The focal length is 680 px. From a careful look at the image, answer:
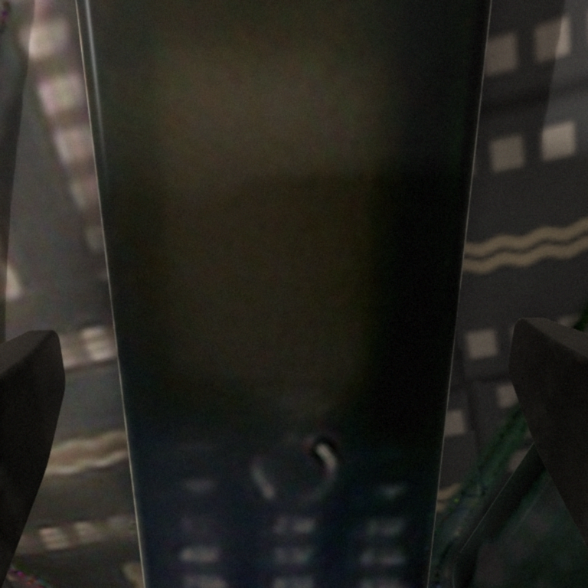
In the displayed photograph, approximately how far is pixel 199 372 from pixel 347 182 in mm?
40

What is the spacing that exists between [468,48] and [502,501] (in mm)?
89

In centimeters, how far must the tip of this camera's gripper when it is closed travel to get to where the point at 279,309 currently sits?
0.8

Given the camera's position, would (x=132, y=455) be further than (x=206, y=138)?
Yes

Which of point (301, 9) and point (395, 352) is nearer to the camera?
point (301, 9)

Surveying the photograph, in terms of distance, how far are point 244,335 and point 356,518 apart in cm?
4.3

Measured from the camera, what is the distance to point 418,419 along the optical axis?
119mm

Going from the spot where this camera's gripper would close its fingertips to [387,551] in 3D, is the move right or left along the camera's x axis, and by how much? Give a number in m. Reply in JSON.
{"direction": "right", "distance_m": 0.018}

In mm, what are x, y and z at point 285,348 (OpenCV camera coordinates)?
(-1, 9, 112)

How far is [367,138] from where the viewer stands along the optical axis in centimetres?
9.9

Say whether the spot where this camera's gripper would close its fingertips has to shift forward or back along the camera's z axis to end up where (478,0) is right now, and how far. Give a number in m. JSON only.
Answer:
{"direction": "back", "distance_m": 0.018}

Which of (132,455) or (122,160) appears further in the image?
(132,455)

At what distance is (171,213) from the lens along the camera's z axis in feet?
0.334

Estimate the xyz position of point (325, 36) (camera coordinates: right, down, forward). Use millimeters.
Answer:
(4, -35, 93)

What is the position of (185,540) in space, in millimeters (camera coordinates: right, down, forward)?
(-20, 46, 127)

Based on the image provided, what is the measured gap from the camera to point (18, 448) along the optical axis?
89 mm

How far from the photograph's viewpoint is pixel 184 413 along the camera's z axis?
11.6cm

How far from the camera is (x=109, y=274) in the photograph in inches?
4.22

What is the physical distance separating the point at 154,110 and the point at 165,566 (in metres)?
0.085

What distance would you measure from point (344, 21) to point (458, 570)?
4.41 inches

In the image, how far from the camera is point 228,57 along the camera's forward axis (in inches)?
3.67

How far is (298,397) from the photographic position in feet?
0.380

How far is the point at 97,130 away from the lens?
97 millimetres

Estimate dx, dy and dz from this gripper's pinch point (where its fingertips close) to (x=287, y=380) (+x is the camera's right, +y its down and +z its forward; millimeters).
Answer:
(-1, 5, 4)

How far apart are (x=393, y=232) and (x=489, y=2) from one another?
3.4 centimetres
